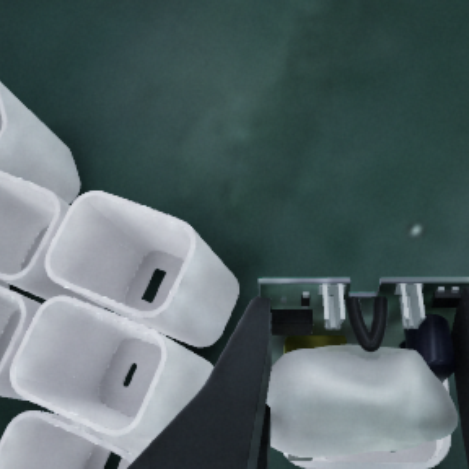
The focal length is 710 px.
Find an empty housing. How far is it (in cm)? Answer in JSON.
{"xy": [88, 383], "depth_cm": 23.7}
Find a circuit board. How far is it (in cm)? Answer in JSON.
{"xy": [352, 393], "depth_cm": 11.2}
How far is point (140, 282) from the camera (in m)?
0.254
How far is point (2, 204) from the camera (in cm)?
24.5
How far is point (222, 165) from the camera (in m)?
0.266
